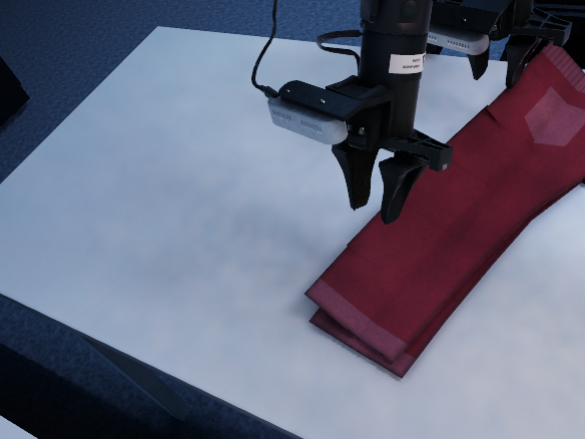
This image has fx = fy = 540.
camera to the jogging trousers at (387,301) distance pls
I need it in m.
Approximately 0.561 metres.

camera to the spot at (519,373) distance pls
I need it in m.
Approximately 0.492 metres.

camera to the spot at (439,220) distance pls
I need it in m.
Approximately 0.603 metres.

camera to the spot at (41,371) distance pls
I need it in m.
Approximately 1.542 metres.

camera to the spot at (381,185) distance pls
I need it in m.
Approximately 0.675 metres.

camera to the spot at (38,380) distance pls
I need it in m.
Approximately 1.525 metres.

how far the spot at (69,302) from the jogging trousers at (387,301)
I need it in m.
Estimated: 0.398 metres.

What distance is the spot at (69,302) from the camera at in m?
Approximately 0.678 metres.

